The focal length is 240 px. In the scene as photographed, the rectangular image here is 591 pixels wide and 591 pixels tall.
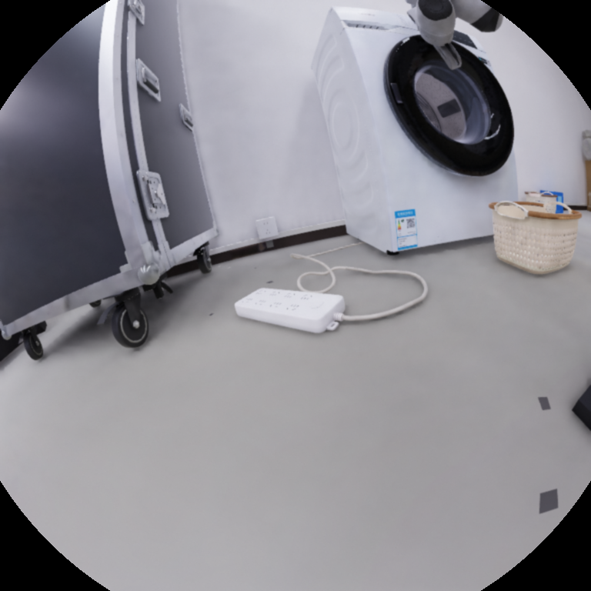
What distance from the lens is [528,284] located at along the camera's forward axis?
350 mm

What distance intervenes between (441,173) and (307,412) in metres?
0.682

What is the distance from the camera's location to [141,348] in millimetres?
458

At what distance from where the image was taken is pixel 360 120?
1.770 feet

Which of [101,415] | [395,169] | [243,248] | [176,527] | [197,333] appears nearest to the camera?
[176,527]

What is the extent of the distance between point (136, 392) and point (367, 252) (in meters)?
0.752

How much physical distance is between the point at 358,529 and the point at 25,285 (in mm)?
859

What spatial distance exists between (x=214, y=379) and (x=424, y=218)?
0.642 meters

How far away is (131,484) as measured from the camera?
0.162 meters

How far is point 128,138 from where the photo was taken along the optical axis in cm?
34.0

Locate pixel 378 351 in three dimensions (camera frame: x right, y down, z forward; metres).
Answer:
(0.116, 0.078, 0.316)

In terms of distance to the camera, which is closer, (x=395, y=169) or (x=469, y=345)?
(x=469, y=345)

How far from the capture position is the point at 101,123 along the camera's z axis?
276 millimetres

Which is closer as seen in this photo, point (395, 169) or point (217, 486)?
point (217, 486)

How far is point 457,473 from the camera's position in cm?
13.1

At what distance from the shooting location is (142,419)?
26.1 centimetres

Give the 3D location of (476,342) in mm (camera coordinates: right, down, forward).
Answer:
(257, 66, 269)

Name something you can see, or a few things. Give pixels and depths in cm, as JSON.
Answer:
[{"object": "laundry basket", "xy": [505, 212], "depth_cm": 48.5}, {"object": "power strip cable", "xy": [302, 256], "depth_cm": 70.9}, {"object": "white power strip", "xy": [288, 304], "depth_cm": 44.8}]
